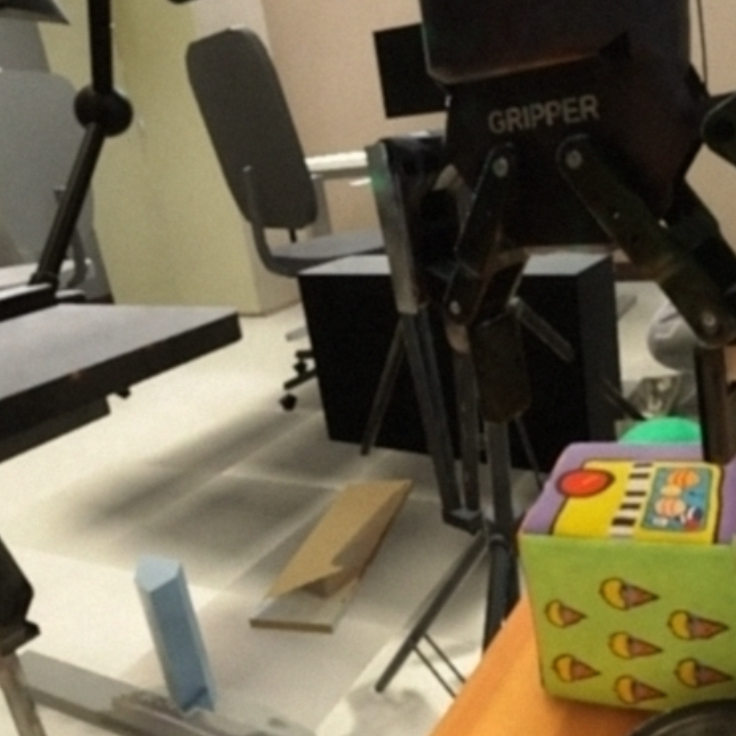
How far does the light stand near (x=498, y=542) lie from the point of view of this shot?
approximately 2.4 ft
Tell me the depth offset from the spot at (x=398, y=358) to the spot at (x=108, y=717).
approximately -1.4 ft
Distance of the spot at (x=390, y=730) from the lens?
approximately 3.4 ft
